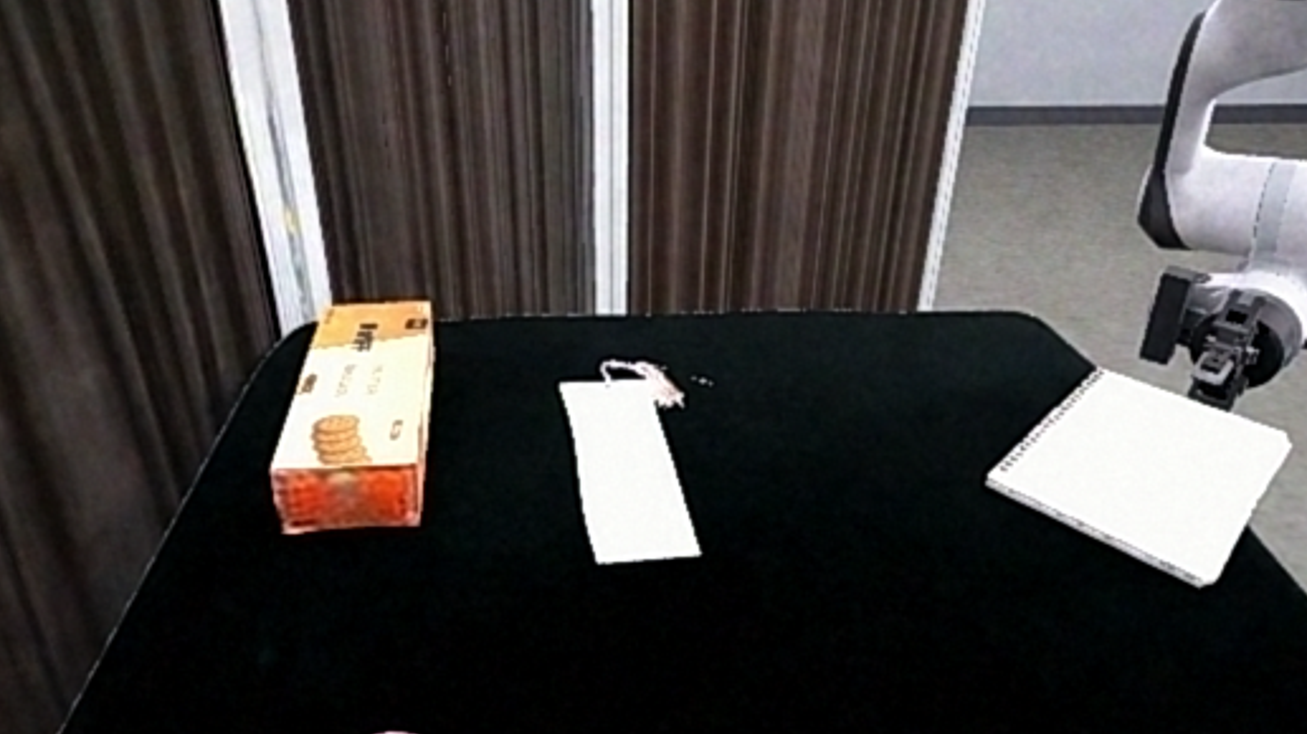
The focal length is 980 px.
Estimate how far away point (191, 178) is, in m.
0.805
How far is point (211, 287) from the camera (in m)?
0.851
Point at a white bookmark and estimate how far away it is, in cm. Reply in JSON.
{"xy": [604, 418], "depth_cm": 75.3}
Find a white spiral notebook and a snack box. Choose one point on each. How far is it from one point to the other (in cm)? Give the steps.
White spiral notebook: pixel (1186, 461), depth ≈ 70.7 cm
Snack box: pixel (378, 383), depth ≈ 69.5 cm
Difference in the image plane ≈ 58.3 cm
Depth difference = 70.7 - 69.5 = 1.2 cm
Straight-line distance = sqrt(difference in the image plane^2 + depth difference^2) = sqrt(58.3^2 + 1.2^2) = 58.3 cm
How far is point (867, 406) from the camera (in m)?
0.780
